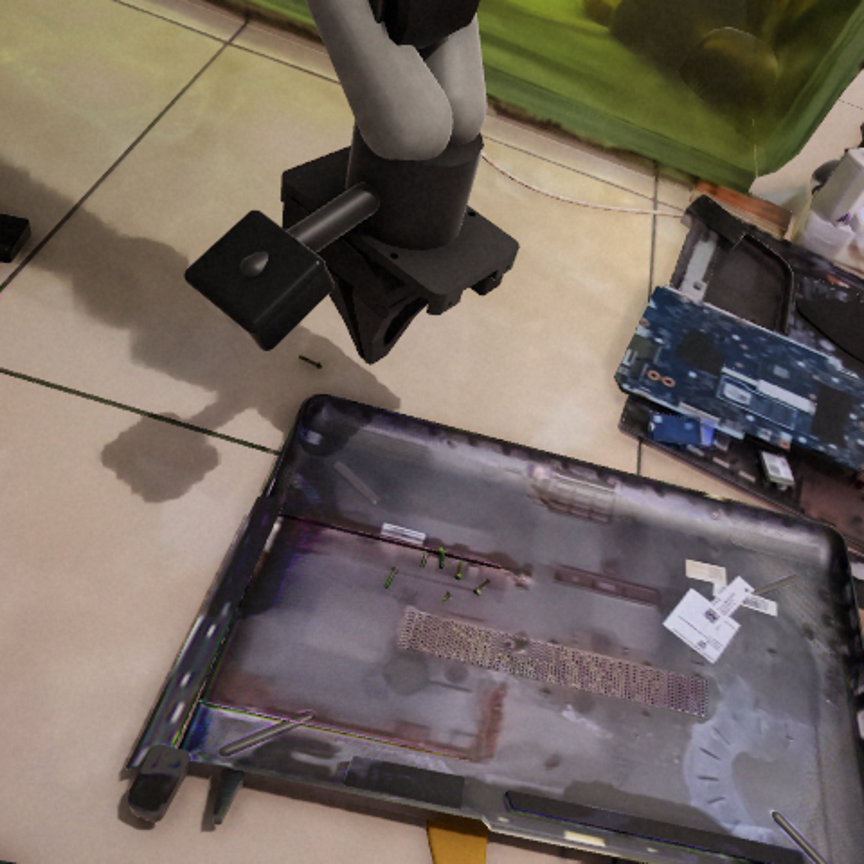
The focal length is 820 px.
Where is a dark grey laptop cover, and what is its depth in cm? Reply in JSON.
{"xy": [789, 800], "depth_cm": 40.0}
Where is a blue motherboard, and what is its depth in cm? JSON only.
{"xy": [672, 375], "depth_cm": 58.7}
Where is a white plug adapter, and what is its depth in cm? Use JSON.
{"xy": [841, 231], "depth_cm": 74.9}
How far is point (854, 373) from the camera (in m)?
0.644
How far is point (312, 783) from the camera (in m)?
0.338
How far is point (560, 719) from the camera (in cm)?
39.7
